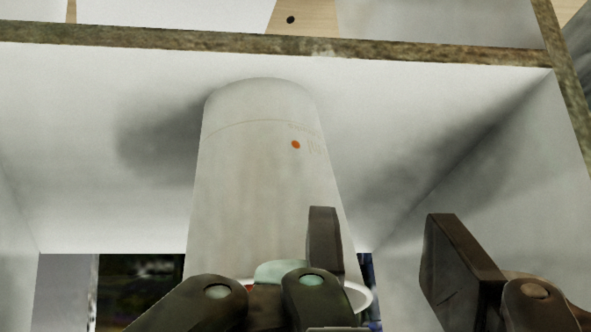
tcp to the surface at <527, 174> along the approach axis, how far
Answer in centimetres.
Answer: Approx. 16.9 cm.
How should I move, left or right, to get my gripper in line with the surface at <234, 64>?
Answer: That's left.
To center the gripper on the surface at <527, 174>, go left or right?
Answer: I'd say right.
What's the image-vertical offset of the surface at <334, 64> from the gripper's line in the wrist camera (centimetres)?
Answer: It's 1.9 cm up.
